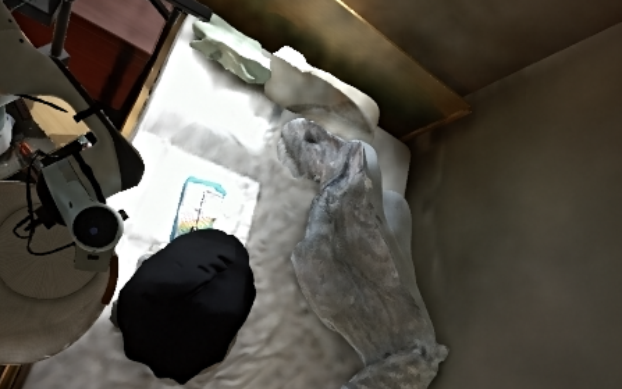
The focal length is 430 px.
Question: Am I right that the black cloth located at (x=194, y=306) is closer to the camera than the pillow located at (x=348, y=113), or not?
Answer: yes

Question: Is the grey blanket located at (x=355, y=295) nearer the camera than the point at (x=419, y=163), or is it the reverse? Reply in plain English.
Answer: Between the grey blanket located at (x=355, y=295) and the point at (x=419, y=163), the one more in the foreground is the grey blanket located at (x=355, y=295).

Question: For this image, determine the depth of the point at (x=496, y=314). Reply in plain English.
Answer: The depth at the point at (x=496, y=314) is 1.82 metres.

Question: So how far away from us is the point at (x=181, y=214) in this picture? Reply in plain English.
Answer: In this image, the depth of the point at (x=181, y=214) is roughly 1.64 metres.

Question: I need the actual distance from the grey blanket located at (x=355, y=295) to the point at (x=568, y=247), not the on-screen one. Reply in plain English.
Answer: The distance from the grey blanket located at (x=355, y=295) to the point at (x=568, y=247) is 0.85 metres.

